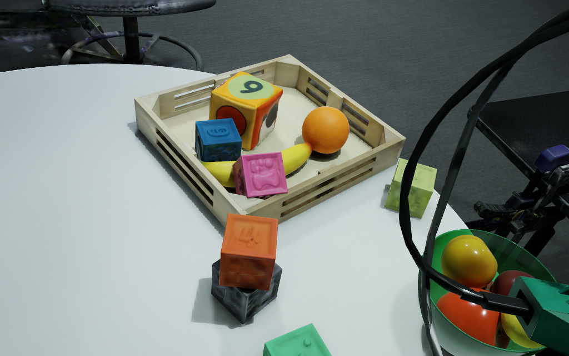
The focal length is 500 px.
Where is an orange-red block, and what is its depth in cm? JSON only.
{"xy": [248, 251], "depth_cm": 48.1}
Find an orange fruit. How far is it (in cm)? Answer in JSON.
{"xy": [327, 130], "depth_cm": 72.2}
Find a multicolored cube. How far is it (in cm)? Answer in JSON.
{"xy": [256, 110], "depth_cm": 70.3}
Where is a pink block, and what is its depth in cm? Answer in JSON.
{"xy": [251, 176], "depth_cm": 61.6}
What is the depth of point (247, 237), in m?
0.495
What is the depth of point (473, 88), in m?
0.266
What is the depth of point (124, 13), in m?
1.406
